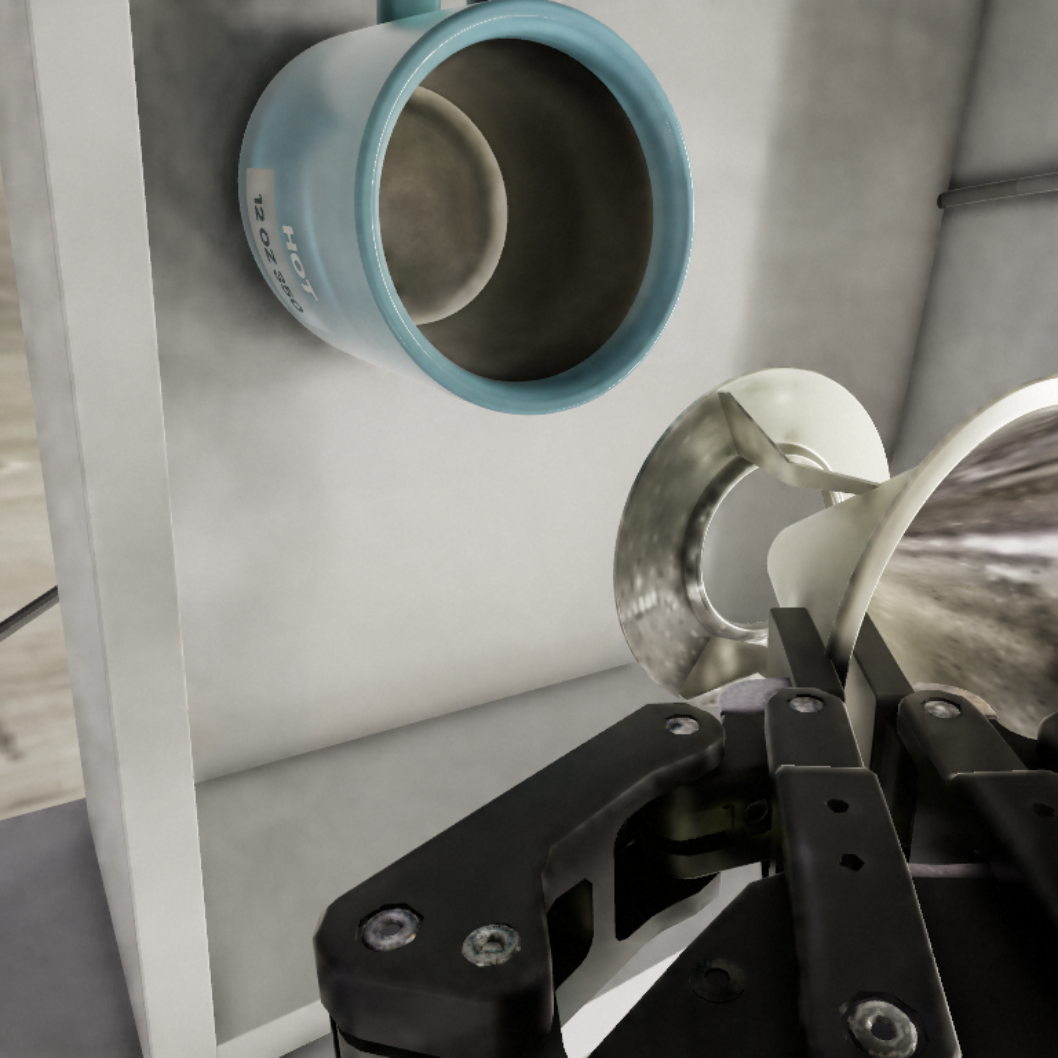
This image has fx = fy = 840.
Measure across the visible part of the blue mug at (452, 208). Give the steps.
True size ≈ 10.7 cm
Endpoints: (239, 208), (695, 208)
Apparent size = 695 - 239 = 456 px
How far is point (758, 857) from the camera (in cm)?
12.0
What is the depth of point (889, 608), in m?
0.224
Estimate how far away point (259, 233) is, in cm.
19.9
